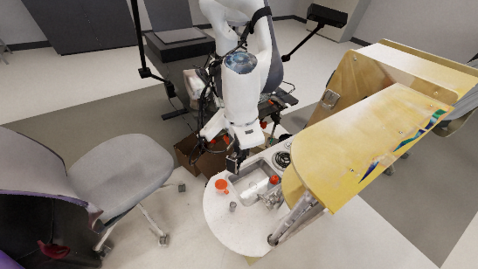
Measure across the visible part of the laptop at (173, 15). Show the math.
Actual size ≈ 33.6 cm
Edge pixels: (150, 23), (190, 10)
Apparent size = sqrt((190 - 150)^2 + (23 - 10)^2) = 42 px
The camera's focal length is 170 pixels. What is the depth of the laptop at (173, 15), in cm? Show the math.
Distance = focal length * actual size / apparent size = 170 * 33.6 / 42 = 136.0 cm
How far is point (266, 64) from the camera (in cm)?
40.6
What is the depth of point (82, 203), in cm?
61.7
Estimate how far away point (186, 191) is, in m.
1.35
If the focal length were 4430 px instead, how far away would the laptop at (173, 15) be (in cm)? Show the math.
Distance = focal length * actual size / apparent size = 4430 * 33.6 / 42 = 3544.0 cm
